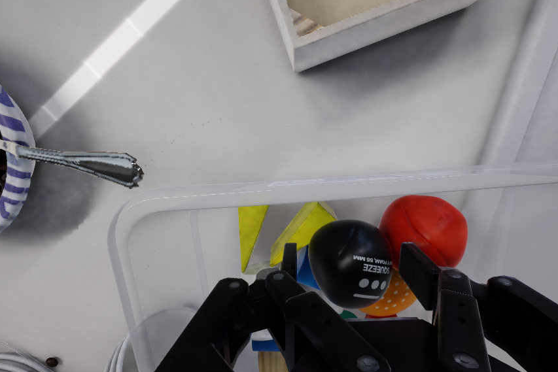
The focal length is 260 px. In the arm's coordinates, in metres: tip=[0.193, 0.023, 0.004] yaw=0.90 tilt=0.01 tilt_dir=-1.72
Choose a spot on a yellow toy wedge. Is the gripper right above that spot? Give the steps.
Yellow toy wedge: at (253, 218)
Where the gripper would land: (338, 233)
Gap right in the image ≈ -0.062 m
Gap up in the image ≈ 0.014 m
Image right, in the arm's axes = (cos(yaw), sin(yaw)) = (cos(0.90), sin(0.90)) = (0.622, 0.783)
Image up, in the arm's axes = (-sin(yaw), cos(yaw)) = (-0.783, 0.622)
Move = gap right × image right + gap up × image up = -0.062 × (0.622, 0.783) + 0.014 × (-0.783, 0.622) = (-0.050, -0.040) m
Target = tip + move = (0.193, 0.023) + (-0.050, -0.040) = (0.143, -0.017) m
Distance to move = √((-0.050)² + (-0.040)²) = 0.064 m
Lined up (within 0.02 m)? 0.064 ≥ 0.02, so no
